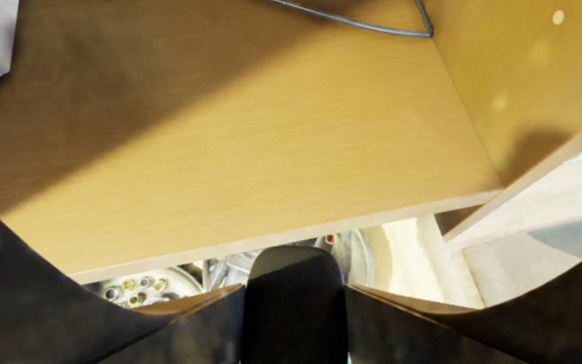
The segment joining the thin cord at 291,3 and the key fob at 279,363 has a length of two hundred fifteen millimetres.
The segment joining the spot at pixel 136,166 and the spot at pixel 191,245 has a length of fifty-six millimetres.
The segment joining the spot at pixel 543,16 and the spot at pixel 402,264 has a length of one hundred ninety-two millimetres.
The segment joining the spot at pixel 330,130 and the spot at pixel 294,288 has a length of one hundred ten millimetres.
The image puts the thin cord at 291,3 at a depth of two hundred thirty-five millimetres.
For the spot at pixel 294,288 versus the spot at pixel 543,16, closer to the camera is the spot at pixel 294,288.
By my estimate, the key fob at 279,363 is ninety-nine millimetres from the camera.
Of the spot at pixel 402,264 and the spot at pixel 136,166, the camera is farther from the spot at pixel 402,264.
